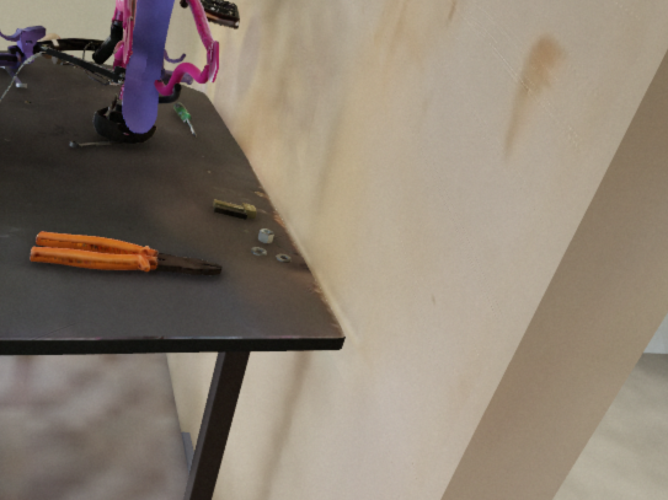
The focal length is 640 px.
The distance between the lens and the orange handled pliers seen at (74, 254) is 760 mm.
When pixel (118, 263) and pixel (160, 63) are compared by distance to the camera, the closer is pixel (118, 263).
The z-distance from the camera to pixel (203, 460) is 972 mm.
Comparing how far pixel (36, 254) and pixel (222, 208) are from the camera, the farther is pixel (222, 208).
